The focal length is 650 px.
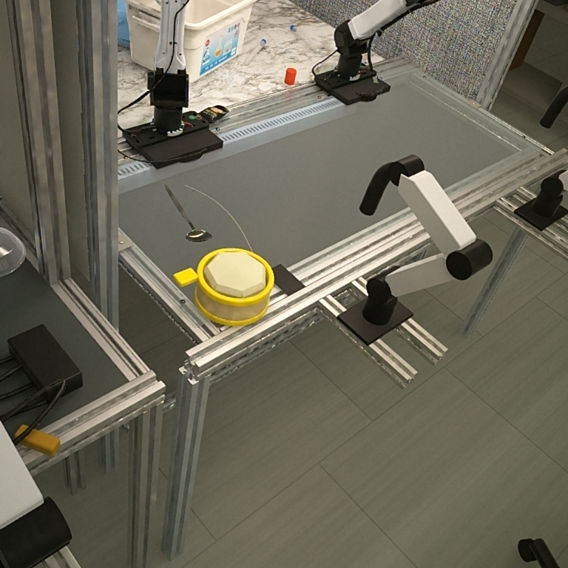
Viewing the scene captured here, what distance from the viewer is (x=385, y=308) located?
3.746ft

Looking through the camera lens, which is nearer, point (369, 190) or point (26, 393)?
point (26, 393)

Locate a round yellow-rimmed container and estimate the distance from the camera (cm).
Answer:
[234, 302], 107.6 cm

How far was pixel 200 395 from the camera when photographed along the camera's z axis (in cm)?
113.3

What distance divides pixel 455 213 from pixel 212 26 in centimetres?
93.1

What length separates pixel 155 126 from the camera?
1.45m

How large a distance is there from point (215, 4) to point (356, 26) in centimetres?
41.4

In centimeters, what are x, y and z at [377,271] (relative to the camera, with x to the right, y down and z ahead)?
(19.2, -2.5, 133.5)

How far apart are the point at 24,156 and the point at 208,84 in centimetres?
72.8

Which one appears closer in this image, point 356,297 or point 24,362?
point 24,362

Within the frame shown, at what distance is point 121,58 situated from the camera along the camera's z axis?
171.9cm

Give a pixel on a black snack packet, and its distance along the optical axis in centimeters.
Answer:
(220,113), 156.5 centimeters

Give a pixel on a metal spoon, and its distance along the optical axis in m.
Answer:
[197, 237], 1.263 m

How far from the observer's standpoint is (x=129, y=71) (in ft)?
5.50

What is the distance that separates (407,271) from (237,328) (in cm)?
30.4

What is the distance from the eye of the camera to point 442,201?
38.85 inches

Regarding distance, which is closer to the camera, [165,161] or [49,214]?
[49,214]

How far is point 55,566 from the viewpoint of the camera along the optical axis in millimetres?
798

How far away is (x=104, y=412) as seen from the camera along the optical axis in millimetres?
960

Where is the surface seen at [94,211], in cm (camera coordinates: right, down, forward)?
(-31.9, -12.3, 109.4)
